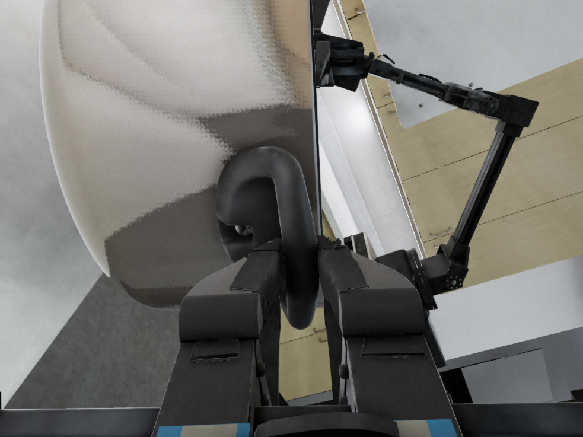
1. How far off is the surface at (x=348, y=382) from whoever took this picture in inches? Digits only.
3.4
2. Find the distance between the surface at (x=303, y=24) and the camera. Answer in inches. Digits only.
7.2
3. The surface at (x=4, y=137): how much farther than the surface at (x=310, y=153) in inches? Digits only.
5.0
